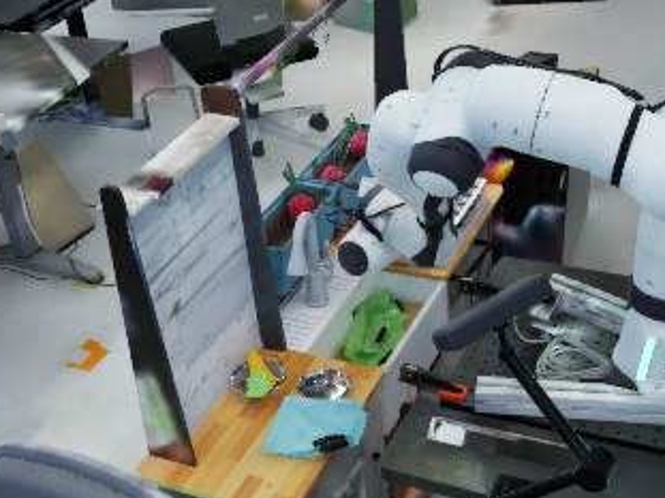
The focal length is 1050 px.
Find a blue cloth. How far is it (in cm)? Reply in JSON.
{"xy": [302, 434], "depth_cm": 177.3}
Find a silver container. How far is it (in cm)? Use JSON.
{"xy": [236, 377], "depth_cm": 189.3}
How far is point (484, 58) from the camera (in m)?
1.49
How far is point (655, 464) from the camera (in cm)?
146.6
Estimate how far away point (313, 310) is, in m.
2.07
